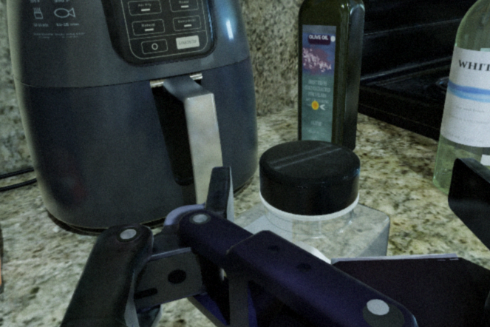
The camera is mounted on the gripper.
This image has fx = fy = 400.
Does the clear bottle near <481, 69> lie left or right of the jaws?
Right.
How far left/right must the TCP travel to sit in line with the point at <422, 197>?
Right 177 millimeters.
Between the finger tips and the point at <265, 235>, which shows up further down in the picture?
The point at <265, 235>.
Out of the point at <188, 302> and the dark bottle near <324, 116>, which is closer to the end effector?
The point at <188, 302>.
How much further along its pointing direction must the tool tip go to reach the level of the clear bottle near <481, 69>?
265 millimeters.
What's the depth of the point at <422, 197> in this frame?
494 millimeters.
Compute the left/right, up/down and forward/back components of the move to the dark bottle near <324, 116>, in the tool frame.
Right 71 millimeters; down 94 millimeters; forward 386 millimeters.
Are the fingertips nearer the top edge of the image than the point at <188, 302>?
Yes.
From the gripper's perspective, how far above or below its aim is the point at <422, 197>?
Down 166 millimeters.
